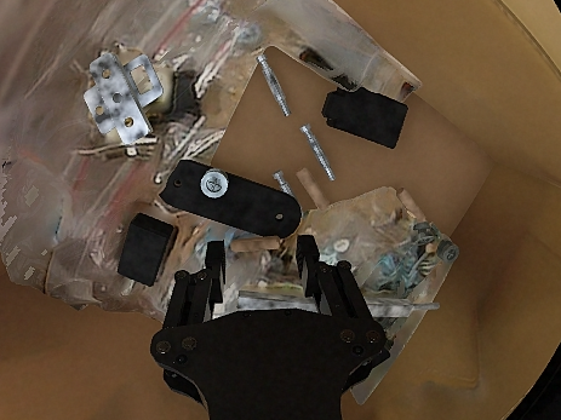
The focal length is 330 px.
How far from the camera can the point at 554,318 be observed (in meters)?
0.12

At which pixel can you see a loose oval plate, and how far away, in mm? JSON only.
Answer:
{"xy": [240, 207], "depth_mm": 190}

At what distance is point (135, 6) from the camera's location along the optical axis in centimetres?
13.9

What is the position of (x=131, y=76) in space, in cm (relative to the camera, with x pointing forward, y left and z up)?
(14.1, 7.4, 6.7)

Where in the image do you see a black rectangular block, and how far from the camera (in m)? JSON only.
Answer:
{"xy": [351, 119], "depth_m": 0.174}

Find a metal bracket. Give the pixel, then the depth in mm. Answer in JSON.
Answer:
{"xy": [107, 91], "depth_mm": 137}

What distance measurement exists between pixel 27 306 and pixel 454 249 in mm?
291

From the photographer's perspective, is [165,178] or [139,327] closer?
[165,178]

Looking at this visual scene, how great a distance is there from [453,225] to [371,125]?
0.11 m

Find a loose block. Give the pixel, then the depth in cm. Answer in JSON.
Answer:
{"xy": [142, 255], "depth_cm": 17.2}

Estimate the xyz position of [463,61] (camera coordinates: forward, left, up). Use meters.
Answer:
(0.105, -0.073, 0.057)

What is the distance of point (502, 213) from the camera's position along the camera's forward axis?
19.0 centimetres

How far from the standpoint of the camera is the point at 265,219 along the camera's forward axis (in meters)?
0.19

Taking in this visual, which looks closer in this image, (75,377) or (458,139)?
(75,377)

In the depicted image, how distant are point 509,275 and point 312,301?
0.13 metres

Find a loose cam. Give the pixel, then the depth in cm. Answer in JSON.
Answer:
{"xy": [215, 176], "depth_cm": 17.1}

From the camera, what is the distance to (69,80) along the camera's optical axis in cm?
13.9

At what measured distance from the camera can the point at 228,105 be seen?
175 millimetres

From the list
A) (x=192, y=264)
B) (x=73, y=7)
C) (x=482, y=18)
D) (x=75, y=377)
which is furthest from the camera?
(x=192, y=264)

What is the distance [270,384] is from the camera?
9.9cm

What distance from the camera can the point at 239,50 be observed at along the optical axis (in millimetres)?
167

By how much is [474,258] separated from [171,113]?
21.5cm
